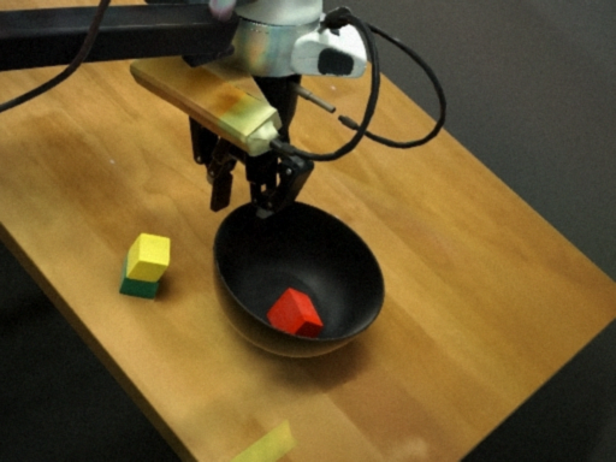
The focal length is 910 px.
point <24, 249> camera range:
836 mm
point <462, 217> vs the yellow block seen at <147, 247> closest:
the yellow block seen at <147, 247>
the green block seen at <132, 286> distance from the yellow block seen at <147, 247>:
42 mm
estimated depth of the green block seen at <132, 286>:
836 mm
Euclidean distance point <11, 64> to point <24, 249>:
427 mm
